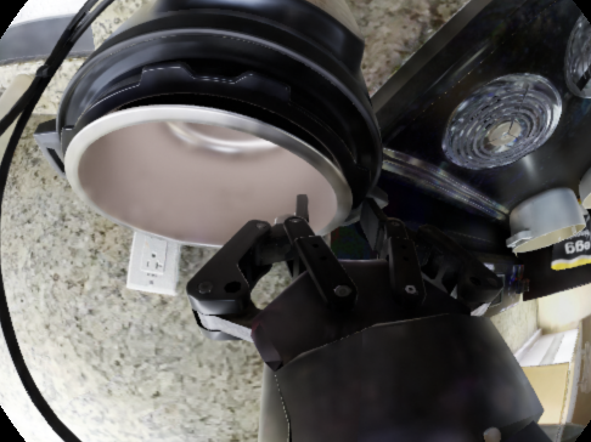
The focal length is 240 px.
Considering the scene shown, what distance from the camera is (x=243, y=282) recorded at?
3.33 inches

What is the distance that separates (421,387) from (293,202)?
210mm

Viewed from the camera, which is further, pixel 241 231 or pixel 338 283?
pixel 241 231

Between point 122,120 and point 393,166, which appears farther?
point 393,166

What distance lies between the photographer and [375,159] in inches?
5.58

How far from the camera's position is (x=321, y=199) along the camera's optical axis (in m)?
0.193

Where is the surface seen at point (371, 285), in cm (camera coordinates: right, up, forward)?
(2.9, -2.5, 8.7)

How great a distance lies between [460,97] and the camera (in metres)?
0.216

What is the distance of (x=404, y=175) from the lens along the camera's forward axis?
0.363m

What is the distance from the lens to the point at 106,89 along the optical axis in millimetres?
76

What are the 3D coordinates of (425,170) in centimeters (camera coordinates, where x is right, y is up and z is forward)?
(21.9, 8.6, 36.5)

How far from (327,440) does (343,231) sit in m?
0.317

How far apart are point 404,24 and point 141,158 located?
1.028ft

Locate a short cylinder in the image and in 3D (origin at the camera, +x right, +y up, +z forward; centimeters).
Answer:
(527,230), at (57.1, -2.2, 40.4)

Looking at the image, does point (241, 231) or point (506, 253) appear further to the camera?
point (506, 253)

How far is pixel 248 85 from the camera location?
0.076 m

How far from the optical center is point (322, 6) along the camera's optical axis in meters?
0.076

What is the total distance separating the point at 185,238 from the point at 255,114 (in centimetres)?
18.0
